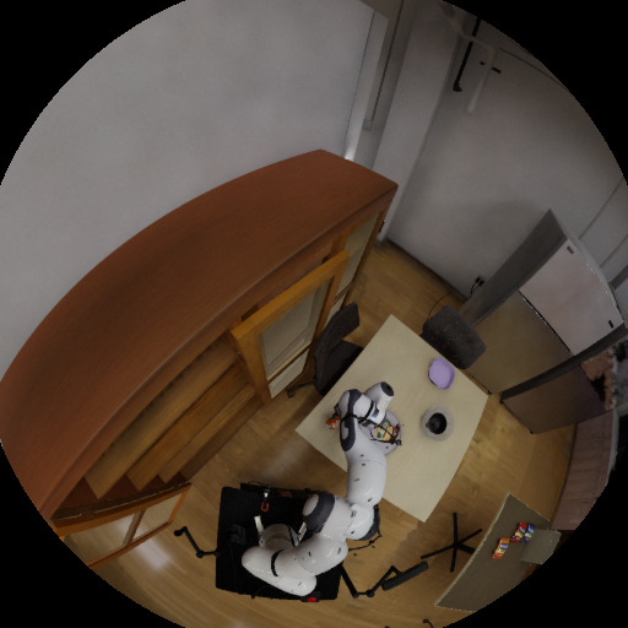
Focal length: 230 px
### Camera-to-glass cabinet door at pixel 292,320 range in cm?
75.4

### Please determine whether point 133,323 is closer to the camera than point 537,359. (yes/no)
Yes.

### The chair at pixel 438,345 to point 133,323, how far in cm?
181.3

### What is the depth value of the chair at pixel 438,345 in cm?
159.9

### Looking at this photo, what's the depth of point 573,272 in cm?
78.6

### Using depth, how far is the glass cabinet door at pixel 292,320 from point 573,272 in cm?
171.2

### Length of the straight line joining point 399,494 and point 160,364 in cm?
120.2

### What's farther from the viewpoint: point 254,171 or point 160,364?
point 254,171

